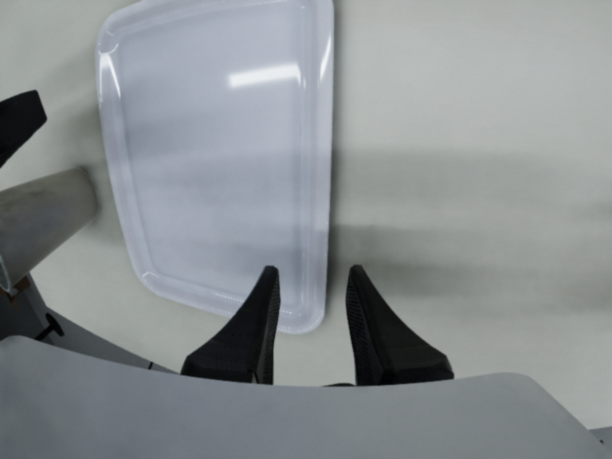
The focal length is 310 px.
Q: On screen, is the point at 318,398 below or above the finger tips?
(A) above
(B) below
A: (B) below
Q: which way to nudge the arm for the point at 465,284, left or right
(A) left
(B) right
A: (B) right
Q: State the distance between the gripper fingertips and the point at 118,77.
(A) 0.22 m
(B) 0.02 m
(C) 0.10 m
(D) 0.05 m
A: (A) 0.22 m
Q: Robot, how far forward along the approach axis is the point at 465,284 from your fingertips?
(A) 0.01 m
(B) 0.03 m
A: (B) 0.03 m
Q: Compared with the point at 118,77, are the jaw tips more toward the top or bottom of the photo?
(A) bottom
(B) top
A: (A) bottom
